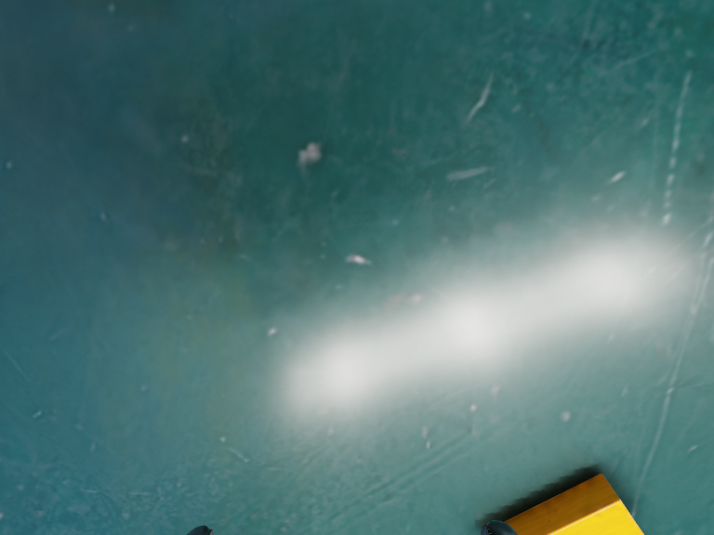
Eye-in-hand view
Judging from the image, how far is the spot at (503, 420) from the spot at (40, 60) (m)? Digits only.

0.206

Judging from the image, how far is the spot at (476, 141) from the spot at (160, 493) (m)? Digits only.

0.193

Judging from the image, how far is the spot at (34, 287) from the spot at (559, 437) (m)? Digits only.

0.210

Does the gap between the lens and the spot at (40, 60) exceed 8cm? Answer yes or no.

Yes.

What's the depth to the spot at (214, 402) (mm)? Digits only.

172

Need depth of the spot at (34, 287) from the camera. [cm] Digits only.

15.9

